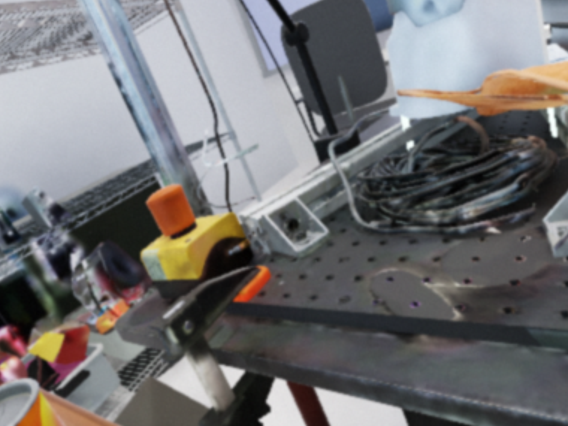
Which has the larger depth value, the clamp at 187,328 or the point at 407,227?
Looking at the clamp at 187,328 and the point at 407,227, the one further back is the point at 407,227.
How far back from the lens is the yellow box at 186,269?
In camera coordinates, the yellow box at 186,269 has a depth of 36.6 centimeters.
closest to cam between the black cable coil at 459,169 and the point at 544,127?
Of the black cable coil at 459,169 and the point at 544,127, the shallower in depth is the black cable coil at 459,169.
Which sits closer to the camera, the point at 177,218 or the point at 449,236, in this frame?
Of the point at 177,218 and the point at 449,236, the one in front from the camera's view is the point at 449,236.
what is distance of the point at 429,5 to the camera
The point at 429,5 is at a depth of 35.7 centimeters.
closer to camera: the point at 242,344 or the point at 423,42?
Between the point at 242,344 and the point at 423,42, the one closer to the camera is the point at 242,344.
Find the real distance, not the image one, between the point at 429,5 and the point at 449,236.
The segment joining the point at 429,5 and the point at 449,236 has a length of 21.5 centimeters.
